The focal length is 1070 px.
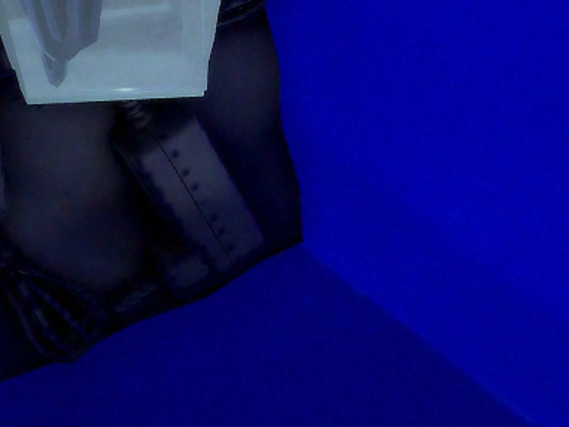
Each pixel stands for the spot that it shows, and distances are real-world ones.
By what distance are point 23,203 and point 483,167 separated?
0.460ft

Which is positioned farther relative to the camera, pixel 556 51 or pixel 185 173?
pixel 185 173

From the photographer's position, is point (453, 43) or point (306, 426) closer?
point (453, 43)

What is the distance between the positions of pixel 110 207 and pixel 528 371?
143 millimetres

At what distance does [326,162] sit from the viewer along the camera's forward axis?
1.174 ft

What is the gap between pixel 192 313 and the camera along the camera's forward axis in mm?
377

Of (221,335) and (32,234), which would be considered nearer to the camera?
(32,234)

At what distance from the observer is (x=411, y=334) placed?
0.350 m

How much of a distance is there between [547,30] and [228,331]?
170 mm

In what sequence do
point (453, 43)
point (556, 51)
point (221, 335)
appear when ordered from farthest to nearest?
point (221, 335) → point (453, 43) → point (556, 51)

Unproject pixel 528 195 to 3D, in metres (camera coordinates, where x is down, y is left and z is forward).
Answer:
(-0.005, -0.061, 0.270)

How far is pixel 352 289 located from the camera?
14.74 inches

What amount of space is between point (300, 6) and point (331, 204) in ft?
0.238

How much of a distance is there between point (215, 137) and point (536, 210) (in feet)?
0.425

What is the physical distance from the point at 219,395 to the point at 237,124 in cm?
9.1

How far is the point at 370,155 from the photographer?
1.085ft

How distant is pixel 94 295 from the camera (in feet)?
1.176

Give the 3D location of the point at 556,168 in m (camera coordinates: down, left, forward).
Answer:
(-0.011, -0.065, 0.256)

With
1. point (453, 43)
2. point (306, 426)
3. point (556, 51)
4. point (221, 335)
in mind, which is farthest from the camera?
point (221, 335)

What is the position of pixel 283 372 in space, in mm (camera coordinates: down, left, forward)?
(51, 0, 344)

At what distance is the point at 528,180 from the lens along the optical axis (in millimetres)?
267

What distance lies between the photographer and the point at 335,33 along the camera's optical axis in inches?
12.51

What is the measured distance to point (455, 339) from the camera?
33.3 cm
